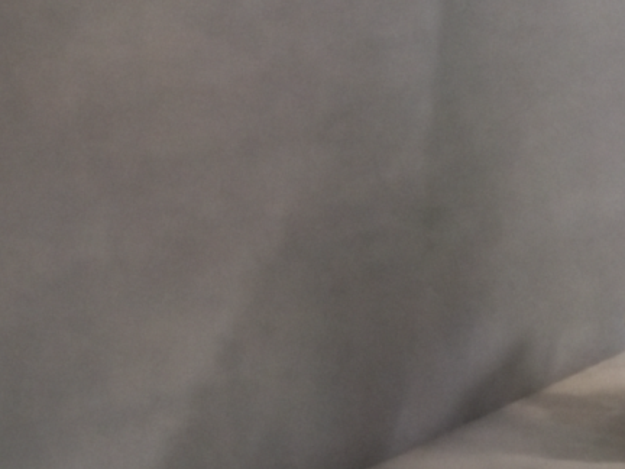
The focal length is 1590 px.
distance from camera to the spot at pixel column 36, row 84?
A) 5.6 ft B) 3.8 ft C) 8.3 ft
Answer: B)
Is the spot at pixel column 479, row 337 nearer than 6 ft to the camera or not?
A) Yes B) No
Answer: A)
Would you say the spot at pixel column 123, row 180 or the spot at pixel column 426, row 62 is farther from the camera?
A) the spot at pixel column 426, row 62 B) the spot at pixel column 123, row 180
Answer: A)
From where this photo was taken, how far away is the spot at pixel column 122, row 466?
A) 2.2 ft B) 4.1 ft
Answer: B)
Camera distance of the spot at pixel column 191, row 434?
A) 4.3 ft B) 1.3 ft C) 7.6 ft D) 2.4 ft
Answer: A)
